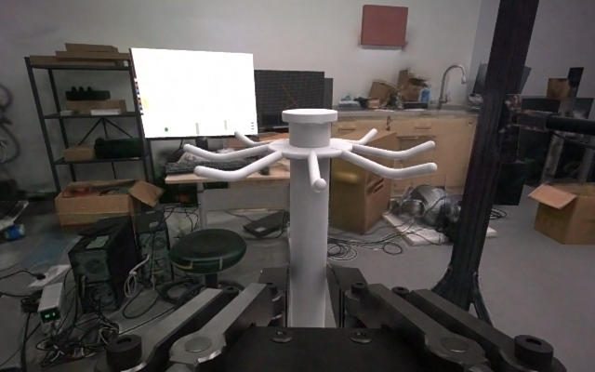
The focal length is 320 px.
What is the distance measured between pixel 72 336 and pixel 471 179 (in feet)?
5.962

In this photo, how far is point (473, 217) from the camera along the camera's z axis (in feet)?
3.987

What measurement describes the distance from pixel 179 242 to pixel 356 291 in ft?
4.462

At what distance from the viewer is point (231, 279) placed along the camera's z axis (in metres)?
1.817

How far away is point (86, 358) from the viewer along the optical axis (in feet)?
4.255

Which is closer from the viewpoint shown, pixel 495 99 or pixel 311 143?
pixel 311 143

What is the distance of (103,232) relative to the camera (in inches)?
62.50

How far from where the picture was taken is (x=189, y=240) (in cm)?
135.4

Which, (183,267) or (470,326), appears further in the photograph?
(183,267)

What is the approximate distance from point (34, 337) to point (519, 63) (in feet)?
7.239

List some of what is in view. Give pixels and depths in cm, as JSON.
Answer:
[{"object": "white hook stand", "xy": [308, 232], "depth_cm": 15.0}]

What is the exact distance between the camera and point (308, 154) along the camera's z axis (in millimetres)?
128

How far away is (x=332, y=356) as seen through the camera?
0.233 ft

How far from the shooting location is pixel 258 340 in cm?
7.7

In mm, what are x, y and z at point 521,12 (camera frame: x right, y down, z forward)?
(700, -543, 991)

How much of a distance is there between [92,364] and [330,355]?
1.609 m

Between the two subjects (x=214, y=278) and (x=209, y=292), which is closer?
(x=209, y=292)

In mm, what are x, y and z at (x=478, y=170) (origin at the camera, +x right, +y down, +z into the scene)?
(672, -57, 1177)
